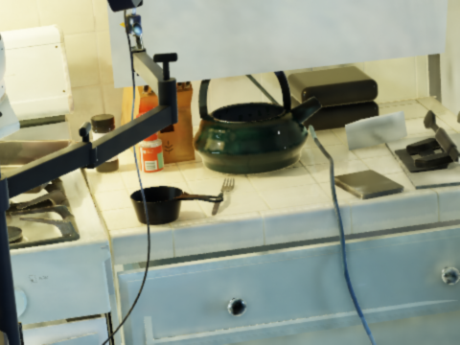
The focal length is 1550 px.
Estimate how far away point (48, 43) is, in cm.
302.1
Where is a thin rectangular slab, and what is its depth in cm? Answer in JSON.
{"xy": [378, 183], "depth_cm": 271.9}
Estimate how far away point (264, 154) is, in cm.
282.6
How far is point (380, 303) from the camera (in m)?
2.656
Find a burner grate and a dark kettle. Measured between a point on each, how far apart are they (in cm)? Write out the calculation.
Burner grate: pixel (69, 228), depth ~ 260.9 cm
Dark kettle: pixel (265, 126), depth ~ 283.8 cm
Difference in the image plane ~ 39.2 cm
Depth difference = 283.8 - 260.9 = 22.9 cm
Total distance = sqrt(difference in the image plane**2 + depth difference**2) = sqrt(39.2**2 + 22.9**2) = 45.4 cm
